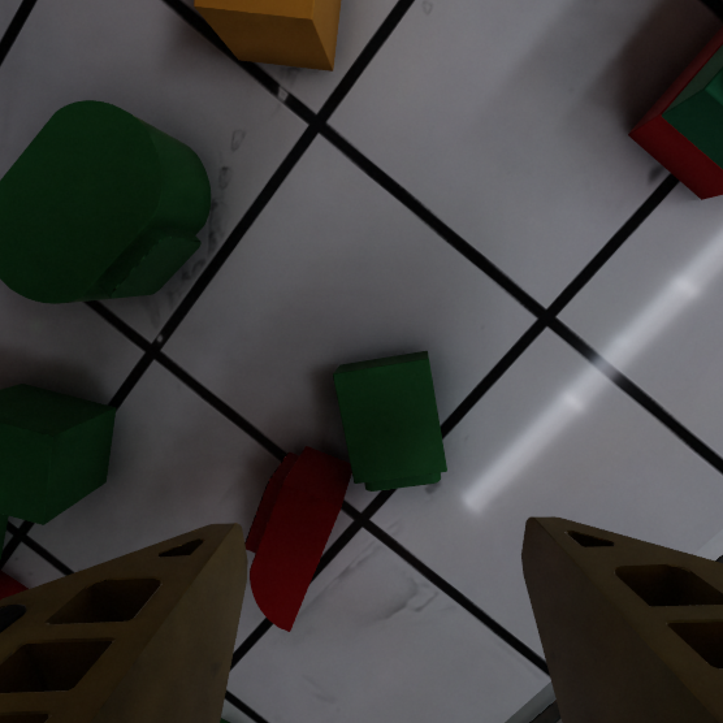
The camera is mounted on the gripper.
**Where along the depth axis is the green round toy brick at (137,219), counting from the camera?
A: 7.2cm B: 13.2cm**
B

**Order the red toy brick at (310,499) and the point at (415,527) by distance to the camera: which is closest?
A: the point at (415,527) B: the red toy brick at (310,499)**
B

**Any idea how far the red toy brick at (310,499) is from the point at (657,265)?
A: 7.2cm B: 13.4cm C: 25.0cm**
B

